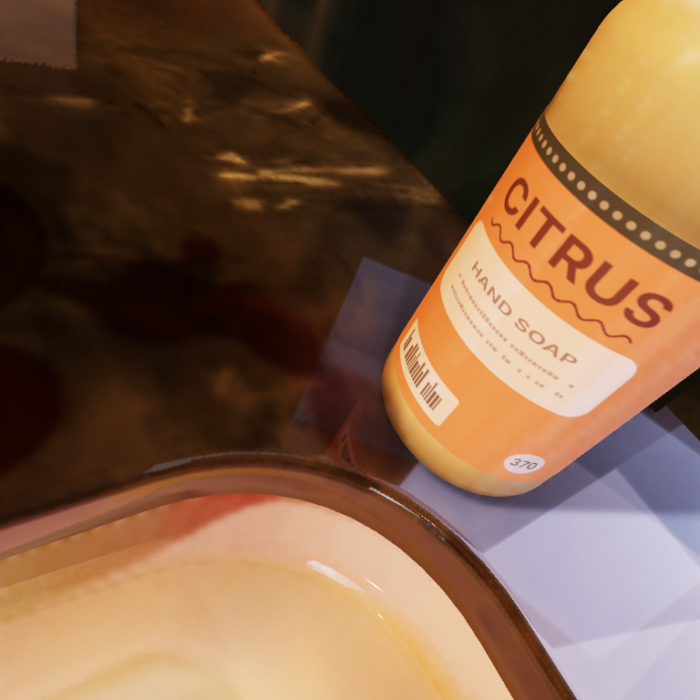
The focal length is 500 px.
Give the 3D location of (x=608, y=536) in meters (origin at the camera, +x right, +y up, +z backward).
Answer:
(0.085, -0.061, -0.166)

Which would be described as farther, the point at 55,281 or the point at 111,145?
the point at 111,145

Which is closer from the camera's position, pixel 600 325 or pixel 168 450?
pixel 600 325

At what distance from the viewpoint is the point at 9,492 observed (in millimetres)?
111

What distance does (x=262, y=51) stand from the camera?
1.089 ft

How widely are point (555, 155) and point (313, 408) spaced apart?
0.313 ft

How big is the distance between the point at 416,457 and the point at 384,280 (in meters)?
0.088

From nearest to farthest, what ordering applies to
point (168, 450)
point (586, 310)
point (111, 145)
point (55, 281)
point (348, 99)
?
1. point (586, 310)
2. point (168, 450)
3. point (55, 281)
4. point (111, 145)
5. point (348, 99)

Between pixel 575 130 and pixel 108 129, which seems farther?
pixel 108 129

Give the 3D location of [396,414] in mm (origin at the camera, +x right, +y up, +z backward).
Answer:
(14, -19, -153)

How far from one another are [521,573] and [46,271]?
0.167 metres

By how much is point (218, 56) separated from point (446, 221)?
0.560 ft

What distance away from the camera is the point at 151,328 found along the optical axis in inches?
6.07

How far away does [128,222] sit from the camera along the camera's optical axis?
7.11 inches

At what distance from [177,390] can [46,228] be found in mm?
75

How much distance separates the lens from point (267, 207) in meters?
0.218

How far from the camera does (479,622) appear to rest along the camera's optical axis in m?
0.146

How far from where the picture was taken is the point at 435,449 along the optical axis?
0.474 ft

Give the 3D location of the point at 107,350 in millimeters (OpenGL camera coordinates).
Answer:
(-69, 0, -144)

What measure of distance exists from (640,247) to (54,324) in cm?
14.6

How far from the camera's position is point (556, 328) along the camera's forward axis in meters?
0.107

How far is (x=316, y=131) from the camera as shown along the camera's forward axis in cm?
28.4

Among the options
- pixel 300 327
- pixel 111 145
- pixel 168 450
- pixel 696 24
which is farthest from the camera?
pixel 111 145
